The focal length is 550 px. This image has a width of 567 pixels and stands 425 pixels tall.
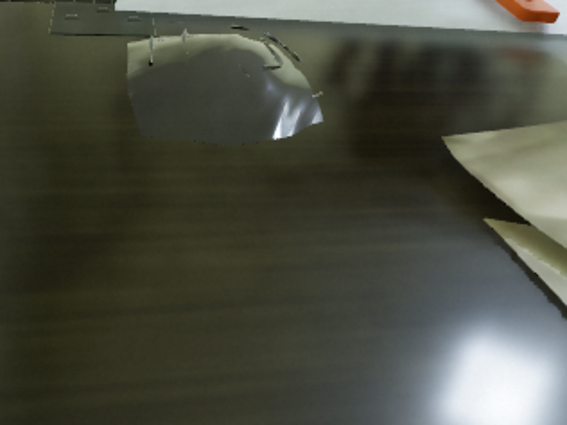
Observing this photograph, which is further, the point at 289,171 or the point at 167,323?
the point at 289,171

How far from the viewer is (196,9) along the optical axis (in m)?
0.233

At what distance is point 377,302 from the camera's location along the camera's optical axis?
0.127 meters

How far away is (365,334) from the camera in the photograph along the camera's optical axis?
0.120 meters

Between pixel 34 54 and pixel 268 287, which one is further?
pixel 34 54

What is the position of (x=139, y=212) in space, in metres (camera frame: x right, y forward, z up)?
(-0.037, 0.135, 0.000)

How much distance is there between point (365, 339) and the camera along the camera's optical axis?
119mm

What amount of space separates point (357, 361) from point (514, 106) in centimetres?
13.9

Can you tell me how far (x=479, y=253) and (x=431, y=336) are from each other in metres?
0.033

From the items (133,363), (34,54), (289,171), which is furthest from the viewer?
(34,54)

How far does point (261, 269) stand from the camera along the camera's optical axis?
0.128 meters

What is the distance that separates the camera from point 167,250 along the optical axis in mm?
127

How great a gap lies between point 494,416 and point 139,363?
67mm

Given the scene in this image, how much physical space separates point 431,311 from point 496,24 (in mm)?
194

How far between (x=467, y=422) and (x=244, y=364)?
0.138ft

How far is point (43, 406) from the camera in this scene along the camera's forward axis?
9.4 centimetres

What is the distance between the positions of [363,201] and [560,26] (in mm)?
193

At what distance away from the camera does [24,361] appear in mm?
100

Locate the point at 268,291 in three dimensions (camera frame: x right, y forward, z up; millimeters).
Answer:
(-4, 124, -17)

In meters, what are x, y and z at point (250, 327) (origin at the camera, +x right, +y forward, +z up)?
(-0.007, 0.116, -0.024)

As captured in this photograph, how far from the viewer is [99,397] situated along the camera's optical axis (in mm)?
98

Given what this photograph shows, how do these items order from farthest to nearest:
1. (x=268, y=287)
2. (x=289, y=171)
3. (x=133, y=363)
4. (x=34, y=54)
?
(x=34, y=54), (x=289, y=171), (x=268, y=287), (x=133, y=363)

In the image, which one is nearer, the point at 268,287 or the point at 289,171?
the point at 268,287
